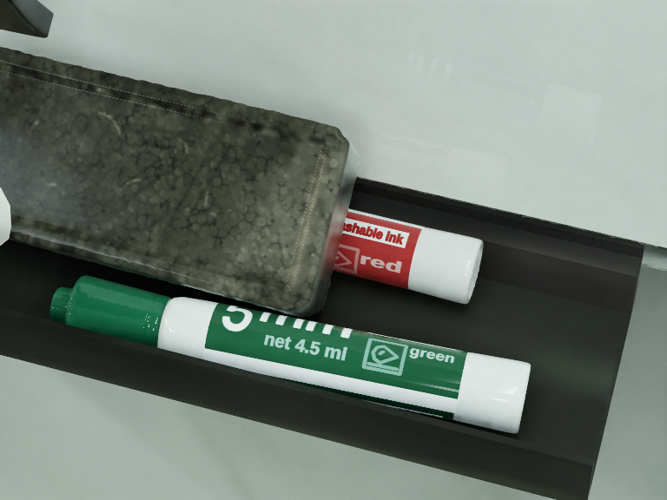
Question: Determine whether the whiteboard eraser seen at (287, 174) is located at a distance greater than 27 cm from the camera.
[a] Yes [b] No
Answer: a

Question: Depth estimate for pixel (262, 460), please.
[a] 129 cm [b] 56 cm [c] 85 cm
Answer: b

Question: For this image, determine the depth of pixel (346, 347).
[a] 42 cm [b] 69 cm
Answer: a

Question: How far does pixel (403, 281) lie from the point of view of this shot?
[a] 28 cm [b] 45 cm
Answer: b

Question: I want to know how far the red marker seen at (368, 242) is from the whiteboard eraser seen at (287, 174). I need it in cm. Roughly is fine.
Answer: 3 cm.

Question: distance camera the red marker seen at (368, 242)
[a] 45 cm [b] 12 cm [c] 7 cm [d] 24 cm
Answer: a

Question: Calculate the distance from pixel (513, 339) to pixel (262, 460).
[a] 8 cm [b] 4 cm [c] 14 cm [d] 2 cm
Answer: c

